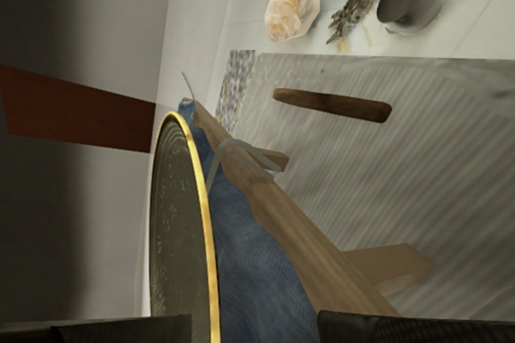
fingertip aim correction toward the brown wooden bar at (330, 105) - 6.4 inches right, 9.6 inches up.
EE-frame vertical error the small metal cup at (404, 17) - 11.9 inches up.
the large gold rimmed tray at (179, 214) forward separation from the gripper tips along the gripper's axis - 8.0 inches.
side offset from the jaws to the light brown wooden bench at (383, 265) - 5.9 inches right.
gripper advance to level with the brown wooden bar at (330, 105) - 10.7 inches.
forward gap from the gripper tips along the gripper's axis to the small metal cup at (404, 17) - 6.1 inches.
